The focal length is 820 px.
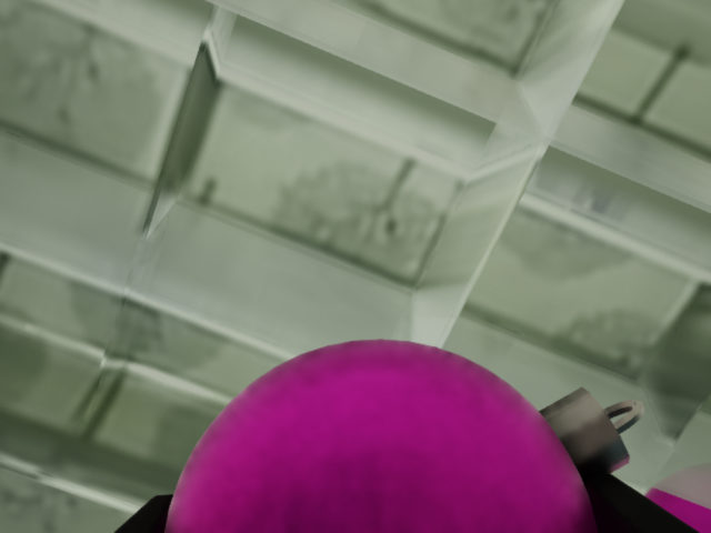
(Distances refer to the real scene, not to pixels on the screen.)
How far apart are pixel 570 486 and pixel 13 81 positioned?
0.181 m

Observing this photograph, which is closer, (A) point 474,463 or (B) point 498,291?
(A) point 474,463

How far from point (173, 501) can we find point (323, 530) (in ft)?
0.085

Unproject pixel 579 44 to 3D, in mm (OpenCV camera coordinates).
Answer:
(44, -44, 161)

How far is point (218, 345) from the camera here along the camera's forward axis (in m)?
0.244

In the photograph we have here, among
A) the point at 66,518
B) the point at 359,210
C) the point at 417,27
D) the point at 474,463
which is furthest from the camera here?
the point at 66,518

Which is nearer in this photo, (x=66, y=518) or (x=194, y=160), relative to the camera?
(x=194, y=160)

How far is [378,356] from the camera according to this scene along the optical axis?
0.324 ft

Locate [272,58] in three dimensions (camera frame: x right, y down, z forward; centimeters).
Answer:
(-2.1, -5.3, 20.7)

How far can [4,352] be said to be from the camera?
0.236 meters

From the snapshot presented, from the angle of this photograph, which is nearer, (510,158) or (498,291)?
(510,158)

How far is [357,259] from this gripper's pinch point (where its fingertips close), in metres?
0.120

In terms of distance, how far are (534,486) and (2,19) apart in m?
0.183

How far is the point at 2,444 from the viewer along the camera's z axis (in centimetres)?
20.8

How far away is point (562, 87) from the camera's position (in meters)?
0.161

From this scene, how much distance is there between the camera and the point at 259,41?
205 mm

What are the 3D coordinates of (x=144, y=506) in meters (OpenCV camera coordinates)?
(-0.027, 0.031, 0.106)

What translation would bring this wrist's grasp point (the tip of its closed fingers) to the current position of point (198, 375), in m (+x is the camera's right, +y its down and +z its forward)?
(-0.051, -0.001, 0.134)

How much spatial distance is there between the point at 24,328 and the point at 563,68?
0.568ft

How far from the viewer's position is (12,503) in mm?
243

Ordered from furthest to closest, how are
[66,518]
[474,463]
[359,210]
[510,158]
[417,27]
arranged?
[66,518], [359,210], [417,27], [510,158], [474,463]

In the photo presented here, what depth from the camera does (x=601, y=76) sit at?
0.203 m

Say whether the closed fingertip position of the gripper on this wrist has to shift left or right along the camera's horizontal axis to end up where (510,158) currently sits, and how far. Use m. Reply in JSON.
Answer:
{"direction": "right", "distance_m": 0.031}

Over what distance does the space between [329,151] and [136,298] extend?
0.066 meters

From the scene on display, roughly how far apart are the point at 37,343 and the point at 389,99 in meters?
0.128

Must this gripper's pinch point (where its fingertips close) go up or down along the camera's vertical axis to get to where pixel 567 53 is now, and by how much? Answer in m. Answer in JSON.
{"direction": "up", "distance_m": 0.078}

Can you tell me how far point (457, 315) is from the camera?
17.8 cm
